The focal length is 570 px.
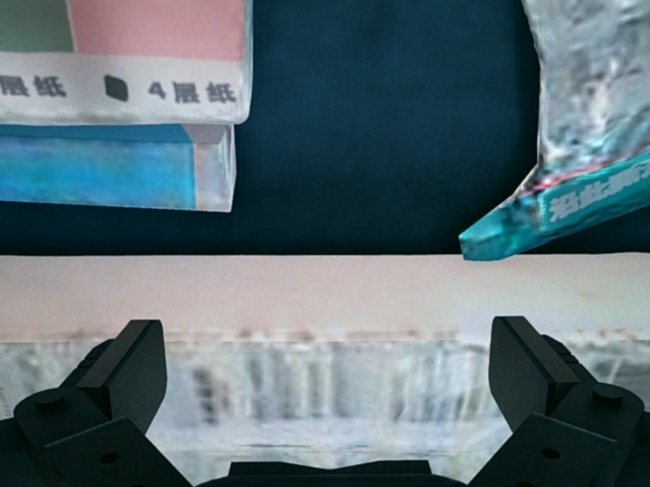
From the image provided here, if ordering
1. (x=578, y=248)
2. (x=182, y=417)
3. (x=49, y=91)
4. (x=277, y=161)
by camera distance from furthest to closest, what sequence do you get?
(x=578, y=248) → (x=277, y=161) → (x=182, y=417) → (x=49, y=91)

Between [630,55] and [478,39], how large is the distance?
0.053m

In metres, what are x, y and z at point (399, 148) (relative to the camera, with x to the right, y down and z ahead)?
(0.031, -0.039, 0.235)

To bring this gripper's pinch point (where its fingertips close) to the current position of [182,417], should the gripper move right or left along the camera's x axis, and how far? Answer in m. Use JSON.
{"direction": "left", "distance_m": 0.053}

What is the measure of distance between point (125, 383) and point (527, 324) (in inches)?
3.67

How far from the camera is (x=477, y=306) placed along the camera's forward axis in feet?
0.683

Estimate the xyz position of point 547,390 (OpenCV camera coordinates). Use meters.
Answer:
(0.043, 0.029, 0.111)

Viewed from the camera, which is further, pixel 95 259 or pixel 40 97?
pixel 95 259

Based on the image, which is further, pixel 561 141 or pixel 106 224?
pixel 106 224

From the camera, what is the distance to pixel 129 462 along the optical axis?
78 mm

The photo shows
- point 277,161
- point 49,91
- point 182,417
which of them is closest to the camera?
point 49,91

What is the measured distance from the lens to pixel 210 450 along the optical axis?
21.5 cm

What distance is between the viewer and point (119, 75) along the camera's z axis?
173 millimetres

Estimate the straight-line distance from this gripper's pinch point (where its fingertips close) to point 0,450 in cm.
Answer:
8.1

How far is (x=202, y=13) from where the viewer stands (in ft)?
0.540

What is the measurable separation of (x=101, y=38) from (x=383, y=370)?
139 millimetres

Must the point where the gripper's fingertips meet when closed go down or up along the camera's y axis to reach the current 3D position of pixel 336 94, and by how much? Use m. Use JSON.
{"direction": "up", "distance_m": 0.086}

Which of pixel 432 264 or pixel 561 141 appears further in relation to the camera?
pixel 432 264

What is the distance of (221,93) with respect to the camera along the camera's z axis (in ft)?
0.575

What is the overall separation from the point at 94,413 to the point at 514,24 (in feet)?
0.642

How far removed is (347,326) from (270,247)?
0.071 meters

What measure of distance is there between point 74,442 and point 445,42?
0.190 metres

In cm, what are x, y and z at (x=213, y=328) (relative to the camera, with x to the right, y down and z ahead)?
(-3.8, 2.9, 19.7)

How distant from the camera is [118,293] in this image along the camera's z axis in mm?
217

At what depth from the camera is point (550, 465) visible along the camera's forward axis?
7.7 cm

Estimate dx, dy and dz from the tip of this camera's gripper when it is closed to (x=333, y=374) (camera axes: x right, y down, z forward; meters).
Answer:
(0.002, 0.020, 0.045)

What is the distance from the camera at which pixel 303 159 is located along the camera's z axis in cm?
23.7
